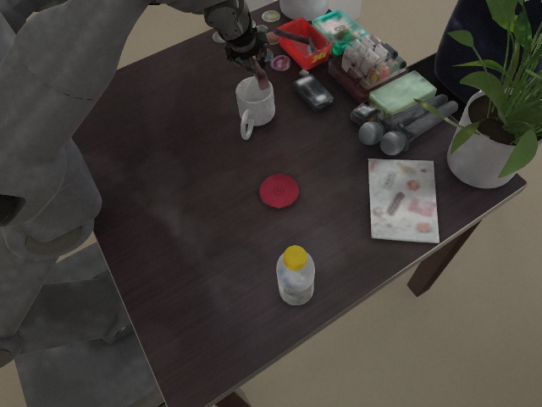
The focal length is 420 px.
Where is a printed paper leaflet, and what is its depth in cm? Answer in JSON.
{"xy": [395, 215], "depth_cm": 90.5}
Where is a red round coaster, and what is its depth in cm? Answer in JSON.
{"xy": [281, 197], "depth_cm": 94.7}
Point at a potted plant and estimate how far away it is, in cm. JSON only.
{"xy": [486, 162], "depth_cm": 85.0}
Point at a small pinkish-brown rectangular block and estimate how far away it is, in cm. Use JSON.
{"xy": [262, 76], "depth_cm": 96.8}
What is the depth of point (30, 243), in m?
0.78
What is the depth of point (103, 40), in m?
0.36
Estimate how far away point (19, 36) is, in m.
0.38
